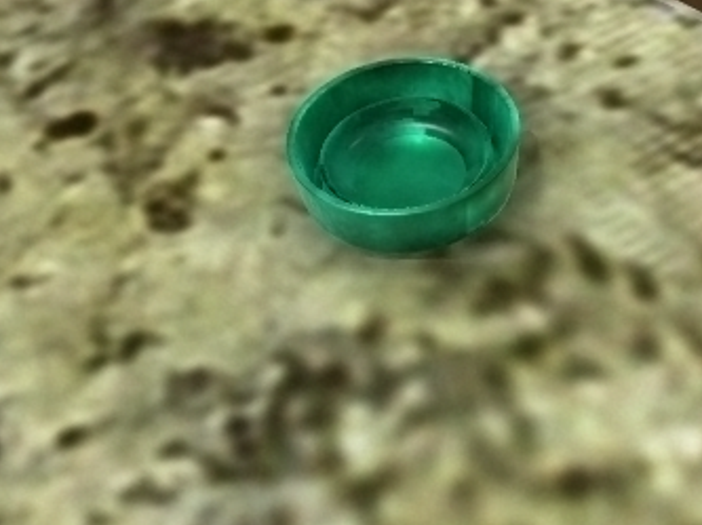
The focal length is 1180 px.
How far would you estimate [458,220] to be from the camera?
0.501ft

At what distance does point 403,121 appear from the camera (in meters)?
0.172

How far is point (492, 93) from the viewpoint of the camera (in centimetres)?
16.4

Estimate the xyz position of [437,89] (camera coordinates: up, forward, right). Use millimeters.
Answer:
(25, 172, 13)

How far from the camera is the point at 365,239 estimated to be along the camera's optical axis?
155mm

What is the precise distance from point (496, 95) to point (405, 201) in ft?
0.064

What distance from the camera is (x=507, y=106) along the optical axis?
16.1cm

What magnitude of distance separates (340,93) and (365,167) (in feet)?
0.037

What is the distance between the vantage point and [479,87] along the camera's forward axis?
166mm

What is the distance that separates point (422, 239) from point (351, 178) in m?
0.019

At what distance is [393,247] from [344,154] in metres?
0.021

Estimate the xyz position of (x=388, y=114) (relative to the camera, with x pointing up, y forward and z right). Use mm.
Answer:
(21, 172, 6)

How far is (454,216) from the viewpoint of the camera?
15.2 centimetres

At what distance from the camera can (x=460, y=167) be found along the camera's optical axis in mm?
165

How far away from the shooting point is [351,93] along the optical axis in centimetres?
17.1

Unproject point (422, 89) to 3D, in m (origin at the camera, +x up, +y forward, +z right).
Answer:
(0.025, 0.172, 0.010)
